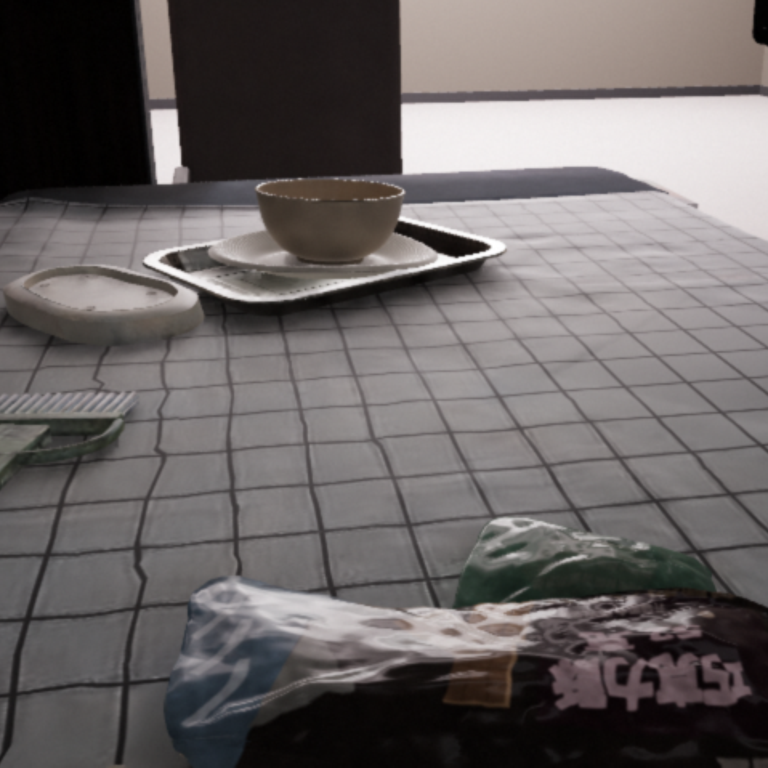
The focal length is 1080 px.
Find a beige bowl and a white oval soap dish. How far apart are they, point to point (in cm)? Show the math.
Beige bowl: at (300, 215), depth ~ 79.6 cm
White oval soap dish: at (71, 303), depth ~ 74.4 cm
Difference in the image plane ~ 16.5 cm
Depth difference = 79.6 - 74.4 = 5.2 cm
Straight-line distance = sqrt(difference in the image plane**2 + depth difference**2) = sqrt(16.5**2 + 5.2**2) = 17.3 cm
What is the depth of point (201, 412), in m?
0.593
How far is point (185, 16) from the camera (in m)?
1.903
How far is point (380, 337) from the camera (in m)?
0.715
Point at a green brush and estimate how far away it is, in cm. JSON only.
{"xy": [21, 440], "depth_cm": 53.8}
